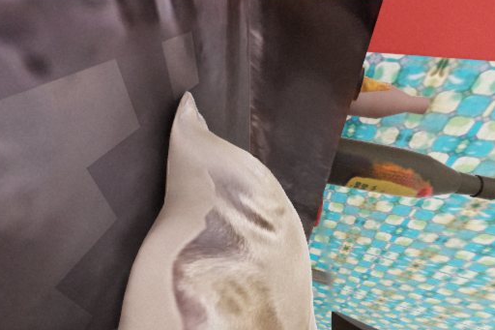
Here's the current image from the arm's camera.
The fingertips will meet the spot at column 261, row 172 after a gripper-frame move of 1.1 cm to the right, 7.7 cm up and 1.9 cm forward.
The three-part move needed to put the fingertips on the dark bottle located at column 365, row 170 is 17.1 cm to the right, 7.6 cm up and 21.0 cm forward.
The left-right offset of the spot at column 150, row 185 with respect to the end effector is 5.3 cm to the left.
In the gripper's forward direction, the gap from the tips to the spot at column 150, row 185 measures 1.3 cm.
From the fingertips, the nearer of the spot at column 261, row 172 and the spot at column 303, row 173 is the spot at column 261, row 172.
